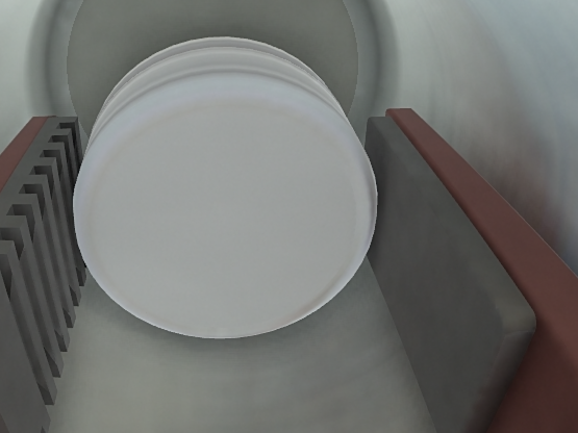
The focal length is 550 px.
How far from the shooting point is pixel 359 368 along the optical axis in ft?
0.263

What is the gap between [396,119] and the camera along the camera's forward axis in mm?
70

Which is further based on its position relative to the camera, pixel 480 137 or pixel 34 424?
pixel 480 137

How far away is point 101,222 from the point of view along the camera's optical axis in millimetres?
63

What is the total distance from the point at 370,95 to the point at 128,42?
0.050 meters

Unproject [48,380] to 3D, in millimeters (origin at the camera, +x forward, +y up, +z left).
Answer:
(50, -17, 24)

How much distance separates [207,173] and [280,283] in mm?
20

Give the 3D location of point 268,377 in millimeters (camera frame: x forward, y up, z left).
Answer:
(85, -26, 3)

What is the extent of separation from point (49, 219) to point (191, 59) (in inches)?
1.02

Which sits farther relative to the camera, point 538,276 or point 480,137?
point 480,137

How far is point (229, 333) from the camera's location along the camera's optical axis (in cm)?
7.7

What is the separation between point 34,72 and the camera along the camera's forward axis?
0.093 metres

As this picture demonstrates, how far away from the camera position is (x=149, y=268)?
68 mm

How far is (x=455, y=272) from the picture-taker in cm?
4.7

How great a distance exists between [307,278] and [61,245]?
0.105ft

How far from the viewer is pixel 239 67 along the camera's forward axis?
0.201 ft

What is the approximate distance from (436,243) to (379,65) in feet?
0.209

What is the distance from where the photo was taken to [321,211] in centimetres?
6.7

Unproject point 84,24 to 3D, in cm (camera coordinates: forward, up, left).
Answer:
(9.4, 3.6, 3.9)
